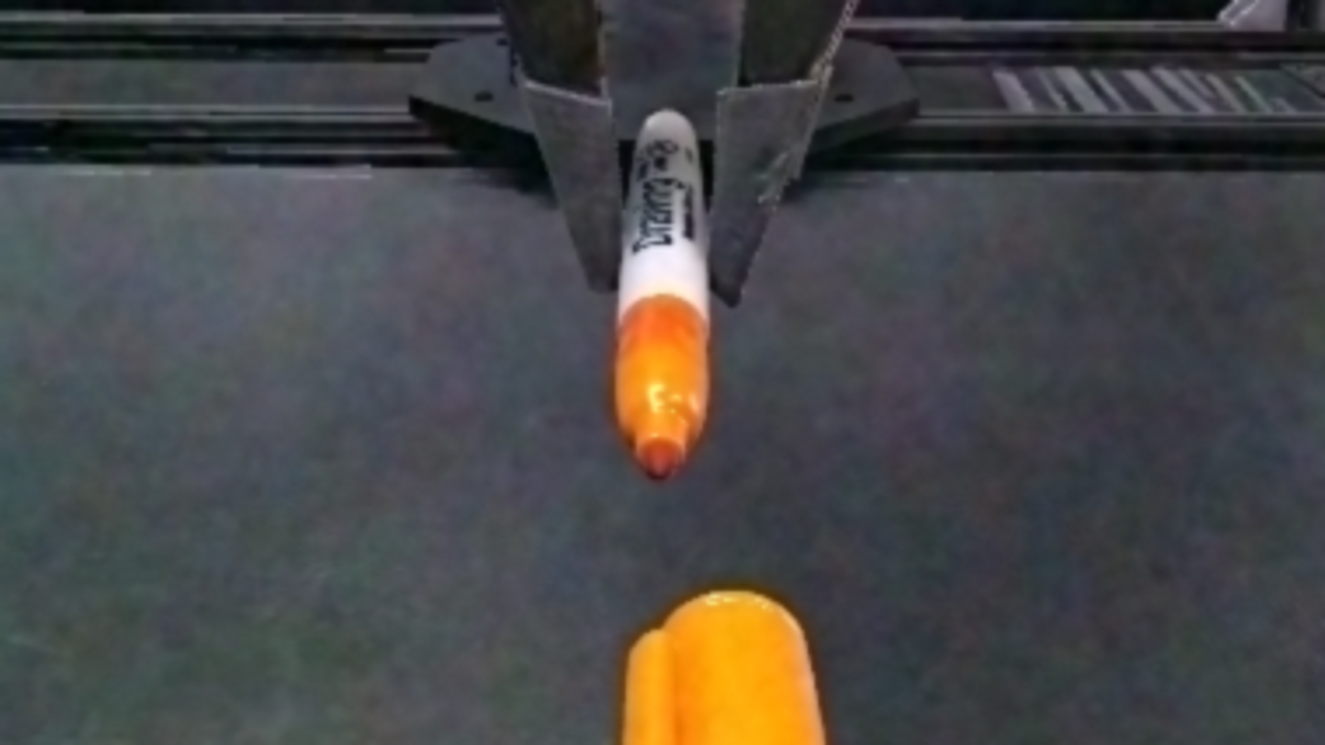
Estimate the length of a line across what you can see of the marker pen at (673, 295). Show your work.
Physical size ~ 1.2 cm
Endpoints: (618, 295), (708, 295)
Size in the image = 708 - 618 = 90 px
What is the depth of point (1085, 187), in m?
0.611
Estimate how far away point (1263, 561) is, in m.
0.360
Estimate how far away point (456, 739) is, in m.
0.300
